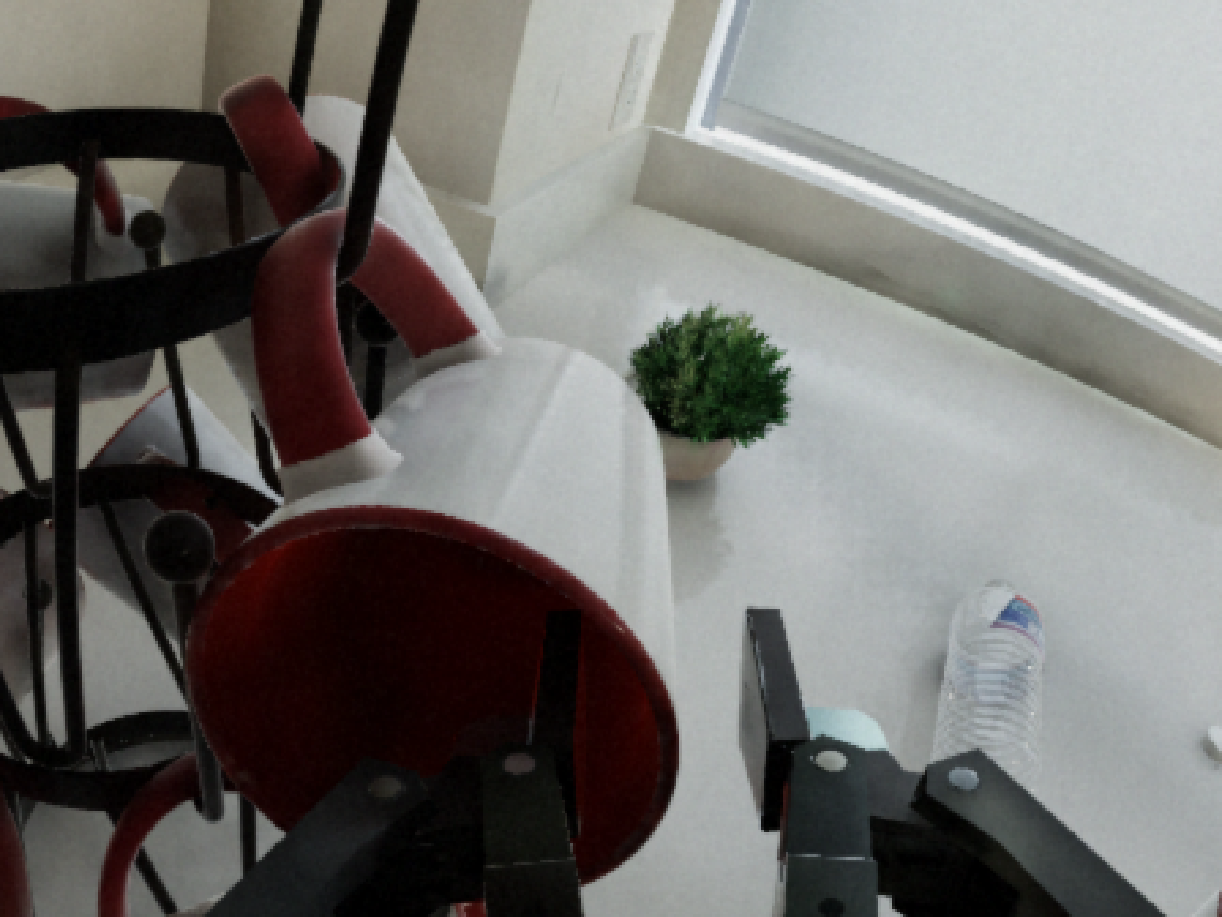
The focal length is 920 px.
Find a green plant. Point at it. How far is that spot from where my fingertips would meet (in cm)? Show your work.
Where the fingertips would meet: pixel (664, 652), depth ~ 17.1 cm
Green plant: pixel (694, 397), depth ~ 61.8 cm
Ahead = object depth - fingertip depth = 61.8 - 17.1 = 44.7 cm
Right of the fingertips ~ 3.5 cm
Down from the fingertips ~ -8.8 cm
Straight-line distance = sqrt(ahead**2 + right**2 + down**2) = sqrt(44.7**2 + 3.5**2 + (-8.8)**2) = 45.7 cm
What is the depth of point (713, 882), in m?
0.423
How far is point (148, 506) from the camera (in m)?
0.309
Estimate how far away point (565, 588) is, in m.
0.132
